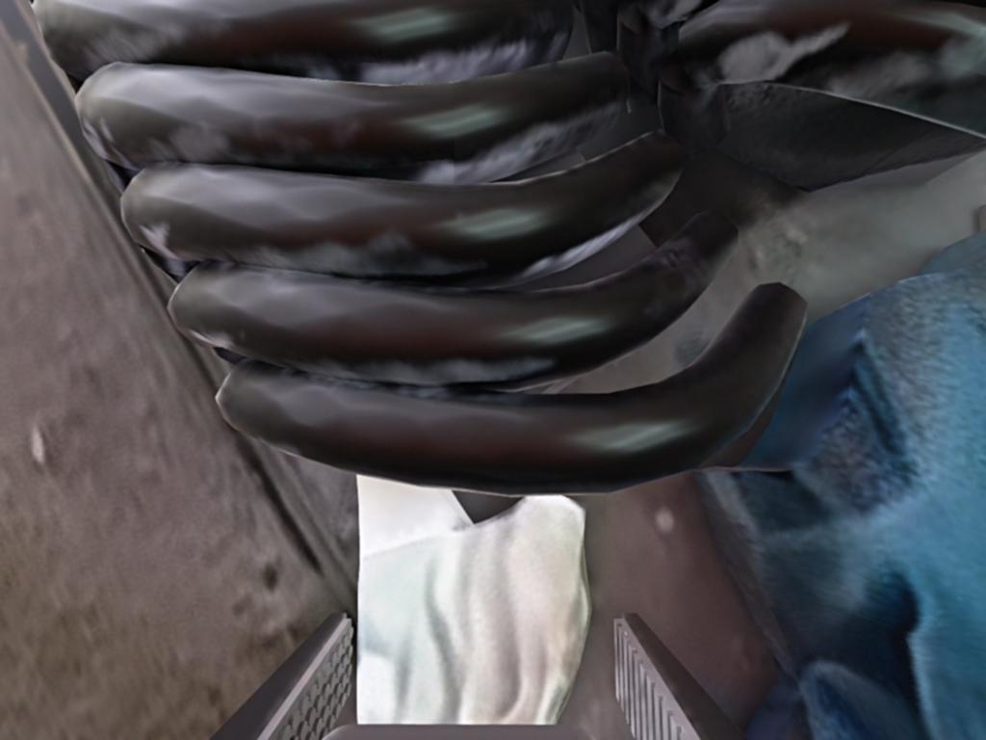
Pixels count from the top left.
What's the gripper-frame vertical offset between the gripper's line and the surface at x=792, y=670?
0.015 m down.

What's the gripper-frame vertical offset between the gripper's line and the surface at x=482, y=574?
0.017 m up.

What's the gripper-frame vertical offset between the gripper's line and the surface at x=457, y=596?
0.009 m up.

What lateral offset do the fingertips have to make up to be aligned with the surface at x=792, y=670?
0.105 m to the right.

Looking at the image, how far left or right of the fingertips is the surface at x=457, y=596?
0.009 m to the left.

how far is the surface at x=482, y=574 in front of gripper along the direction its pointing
~0.006 m.

